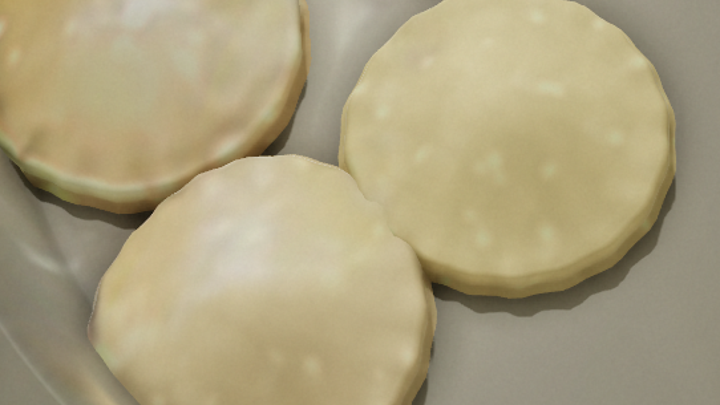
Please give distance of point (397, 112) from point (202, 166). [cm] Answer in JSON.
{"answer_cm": 3.1}
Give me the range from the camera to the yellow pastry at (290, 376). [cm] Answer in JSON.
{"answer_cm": 25.6}
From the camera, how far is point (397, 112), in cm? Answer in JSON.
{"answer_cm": 27.1}
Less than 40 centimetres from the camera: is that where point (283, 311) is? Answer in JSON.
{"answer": true}
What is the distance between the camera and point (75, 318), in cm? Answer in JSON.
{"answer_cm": 26.7}
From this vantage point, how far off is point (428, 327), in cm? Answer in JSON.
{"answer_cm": 26.4}
